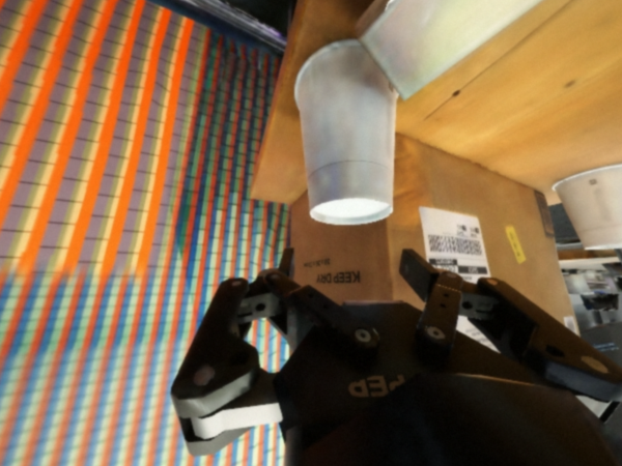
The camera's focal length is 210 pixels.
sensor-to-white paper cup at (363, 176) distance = 5.0 inches.
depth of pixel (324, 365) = 2.7 inches.
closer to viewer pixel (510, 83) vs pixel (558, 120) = Pixel (510, 83).
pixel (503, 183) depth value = 11.6 inches.
